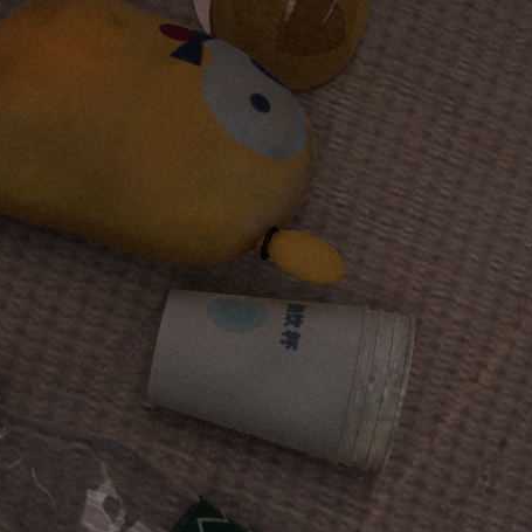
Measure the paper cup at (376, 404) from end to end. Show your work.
True size: about 6.9 cm
Opposite edges: (363, 469), (395, 312)
Size in pixels = sqrt((395 - 363)^2 + (469 - 312)^2) = 160 px
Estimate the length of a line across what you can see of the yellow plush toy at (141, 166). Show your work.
True size: about 10.0 cm
Opposite edges: (117, 249), (185, 25)
Size in pixels = sqrt((185 - 117)^2 + (249 - 25)^2) = 234 px
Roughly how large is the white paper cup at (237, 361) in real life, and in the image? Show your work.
True size: about 8.6 cm
Opposite edges: (155, 345), (357, 386)
Size in pixels = sqrt((357 - 155)^2 + (386 - 345)^2) = 206 px
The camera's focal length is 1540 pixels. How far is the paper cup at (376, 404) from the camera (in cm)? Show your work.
Depth = focal length * true size / size in pixels = 1540 * 6.9 / 160 = 66.4 cm
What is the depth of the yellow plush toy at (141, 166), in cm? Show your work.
Depth = focal length * true size / size in pixels = 1540 * 10.0 / 234 = 65.8 cm
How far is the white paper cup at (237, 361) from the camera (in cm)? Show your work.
Depth = focal length * true size / size in pixels = 1540 * 8.6 / 206 = 64.3 cm
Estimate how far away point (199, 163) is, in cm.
61.8
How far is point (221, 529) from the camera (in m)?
0.63
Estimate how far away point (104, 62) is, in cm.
63.1
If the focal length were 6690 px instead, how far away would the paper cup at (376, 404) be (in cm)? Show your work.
Depth = focal length * true size / size in pixels = 6690 * 6.9 / 160 = 288.5 cm
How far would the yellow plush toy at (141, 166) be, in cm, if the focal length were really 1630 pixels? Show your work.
Depth = focal length * true size / size in pixels = 1630 * 10.0 / 234 = 69.7 cm
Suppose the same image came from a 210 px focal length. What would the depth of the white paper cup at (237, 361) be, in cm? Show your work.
Depth = focal length * true size / size in pixels = 210 * 8.6 / 206 = 8.8 cm
